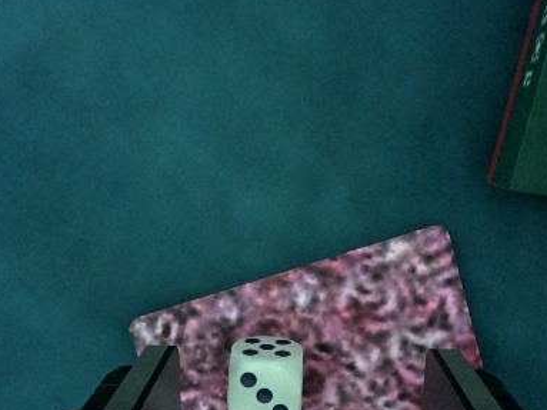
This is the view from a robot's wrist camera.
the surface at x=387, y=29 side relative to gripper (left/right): Right.
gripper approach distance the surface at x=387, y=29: 0.8 inches.
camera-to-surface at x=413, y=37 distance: 6.1 inches.
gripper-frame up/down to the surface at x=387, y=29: Up by 3.2 inches.
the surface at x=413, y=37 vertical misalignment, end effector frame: Up by 3.2 inches.
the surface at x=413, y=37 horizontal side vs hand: Right.
